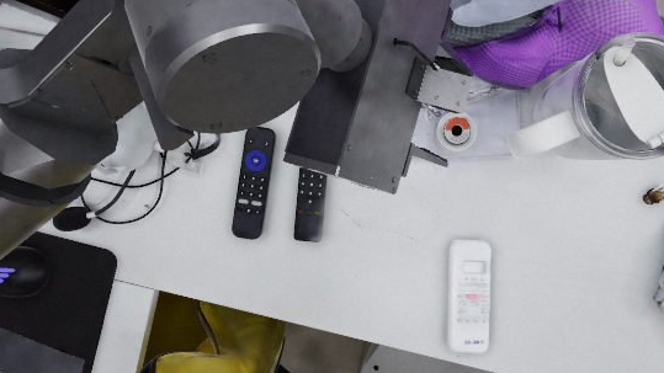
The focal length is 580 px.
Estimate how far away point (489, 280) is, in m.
0.713
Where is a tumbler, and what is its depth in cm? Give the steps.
Pixel: (636, 116)
Opposite edges: (639, 32), (639, 160)
Span in pixels = 160 - 32 = 128 px
Real span: about 10.2 cm
Depth = focal length * real span / span in pixels = 580 * 10.2 / 128 = 46.2 cm
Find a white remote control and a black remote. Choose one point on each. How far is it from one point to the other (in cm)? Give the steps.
White remote control: pixel (476, 312), depth: about 71.2 cm
Black remote: pixel (259, 149), depth: about 72.7 cm
Difference across the image: about 33.4 cm
Depth difference = 72.7 - 71.2 = 1.5 cm
Straight-line distance = sqrt(difference across the image^2 + depth difference^2) = sqrt(33.4^2 + 1.5^2) = 33.4 cm
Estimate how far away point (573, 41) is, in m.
0.618
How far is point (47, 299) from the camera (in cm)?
75.5
